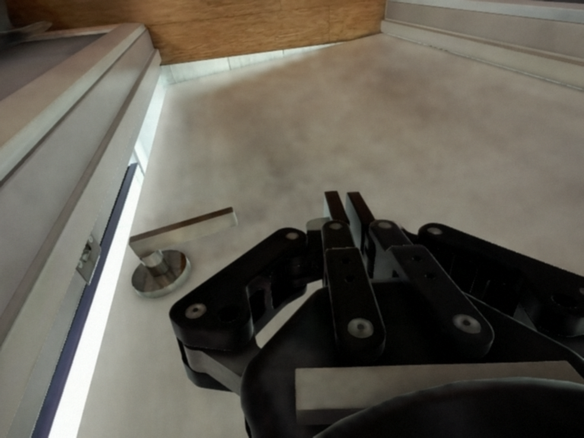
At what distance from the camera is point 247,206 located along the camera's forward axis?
1.526 feet

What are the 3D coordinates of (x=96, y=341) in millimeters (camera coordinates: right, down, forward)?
(-321, 201, 510)

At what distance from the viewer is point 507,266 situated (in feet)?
0.333

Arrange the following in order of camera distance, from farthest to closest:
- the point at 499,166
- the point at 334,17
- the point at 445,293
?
the point at 334,17
the point at 499,166
the point at 445,293

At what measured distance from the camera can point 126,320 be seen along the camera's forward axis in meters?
0.341

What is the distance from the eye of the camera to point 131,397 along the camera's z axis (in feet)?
0.904

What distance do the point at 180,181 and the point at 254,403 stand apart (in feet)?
1.763

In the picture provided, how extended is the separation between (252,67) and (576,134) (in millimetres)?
935

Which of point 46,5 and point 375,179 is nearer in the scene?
point 375,179

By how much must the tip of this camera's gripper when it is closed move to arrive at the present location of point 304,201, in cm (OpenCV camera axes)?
(-0.9, -2.1, 27.8)

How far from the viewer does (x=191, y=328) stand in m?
0.083

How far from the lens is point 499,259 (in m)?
0.104

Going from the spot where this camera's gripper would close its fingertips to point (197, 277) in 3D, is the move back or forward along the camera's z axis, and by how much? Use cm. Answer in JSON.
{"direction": "forward", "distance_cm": 20.0}

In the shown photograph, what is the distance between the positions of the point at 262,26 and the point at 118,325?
1065 millimetres

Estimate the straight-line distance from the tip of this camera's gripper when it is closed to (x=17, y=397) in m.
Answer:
0.240

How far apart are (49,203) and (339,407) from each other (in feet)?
1.112

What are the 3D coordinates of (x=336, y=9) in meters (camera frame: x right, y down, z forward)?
(0.155, -0.732, 1.085)

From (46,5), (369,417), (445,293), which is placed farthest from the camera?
(46,5)

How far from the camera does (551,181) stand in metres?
0.392

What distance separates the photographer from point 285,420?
63 millimetres

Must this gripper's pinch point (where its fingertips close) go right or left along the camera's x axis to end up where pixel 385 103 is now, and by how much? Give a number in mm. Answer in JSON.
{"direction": "right", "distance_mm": 172}

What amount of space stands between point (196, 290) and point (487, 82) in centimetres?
77.7

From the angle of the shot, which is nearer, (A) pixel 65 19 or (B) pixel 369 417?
(B) pixel 369 417

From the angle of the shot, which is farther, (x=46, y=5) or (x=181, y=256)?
(x=46, y=5)

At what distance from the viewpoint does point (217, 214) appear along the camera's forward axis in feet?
1.153

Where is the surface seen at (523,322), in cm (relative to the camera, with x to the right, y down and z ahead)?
(7.1, 3.2, 9.5)

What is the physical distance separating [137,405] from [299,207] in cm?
28.8
